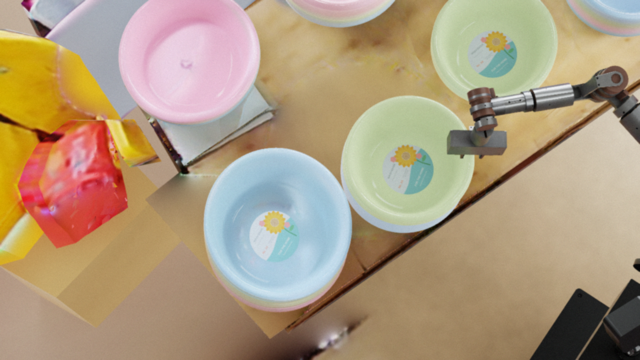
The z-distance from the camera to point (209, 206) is 4.36 metres.
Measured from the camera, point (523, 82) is 4.68 metres away.
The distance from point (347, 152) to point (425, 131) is 0.26 metres.
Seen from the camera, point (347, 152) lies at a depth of 4.42 metres.
